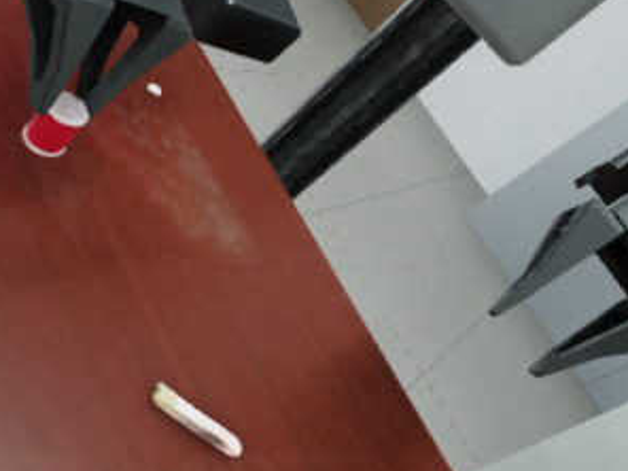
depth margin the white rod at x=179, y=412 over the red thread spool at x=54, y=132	4.9 cm
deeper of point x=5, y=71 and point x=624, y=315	point x=5, y=71
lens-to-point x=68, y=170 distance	39.6 cm
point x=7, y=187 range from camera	35.9 cm
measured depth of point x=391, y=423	48.3 cm
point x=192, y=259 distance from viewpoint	42.9 cm
